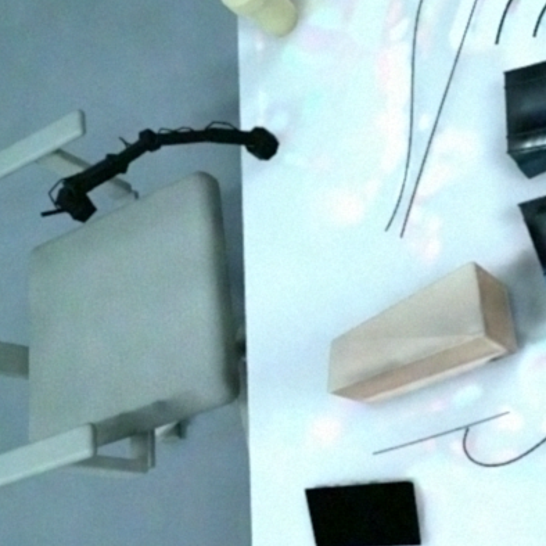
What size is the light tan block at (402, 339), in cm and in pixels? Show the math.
Real size ≈ 21.3 cm
Edges: (328, 366), (508, 302)
Apparent size = √((508 - 328)² + (366 - 302)²) = 191 px
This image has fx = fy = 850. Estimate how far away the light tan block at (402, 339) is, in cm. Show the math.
Distance from the camera = focal length × real size / apparent size = 850 × 21.3 / 191 = 94.8 cm
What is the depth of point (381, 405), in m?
1.019
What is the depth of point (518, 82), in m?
0.978
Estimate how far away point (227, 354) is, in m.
1.468
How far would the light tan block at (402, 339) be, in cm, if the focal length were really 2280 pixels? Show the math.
Distance from the camera = focal length × real size / apparent size = 2280 × 21.3 / 191 = 254.3 cm
